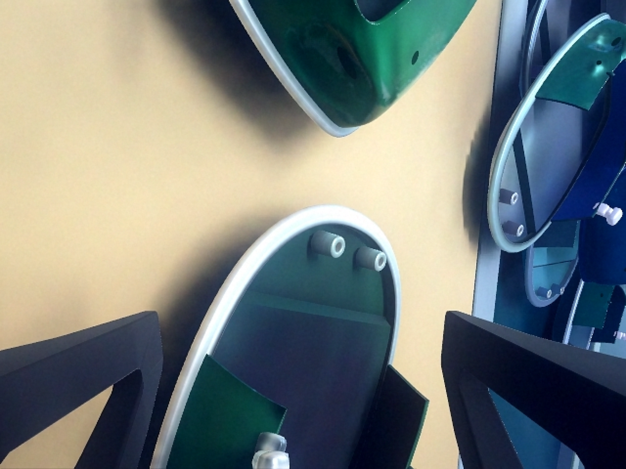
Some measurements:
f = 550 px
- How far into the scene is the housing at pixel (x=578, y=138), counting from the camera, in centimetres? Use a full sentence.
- The housing at pixel (x=578, y=138) sits 45.5 centimetres from the camera.
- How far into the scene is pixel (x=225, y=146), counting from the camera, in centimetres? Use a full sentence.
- Pixel (x=225, y=146) sits 22.2 centimetres from the camera.
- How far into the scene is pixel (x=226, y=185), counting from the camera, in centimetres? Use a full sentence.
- Pixel (x=226, y=185) sits 22.7 centimetres from the camera.
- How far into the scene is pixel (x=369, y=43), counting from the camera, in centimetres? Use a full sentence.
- Pixel (x=369, y=43) sits 17.7 centimetres from the camera.
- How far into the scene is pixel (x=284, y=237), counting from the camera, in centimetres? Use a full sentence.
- Pixel (x=284, y=237) sits 21.0 centimetres from the camera.
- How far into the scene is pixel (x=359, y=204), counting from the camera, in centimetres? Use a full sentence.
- Pixel (x=359, y=204) sits 30.0 centimetres from the camera.
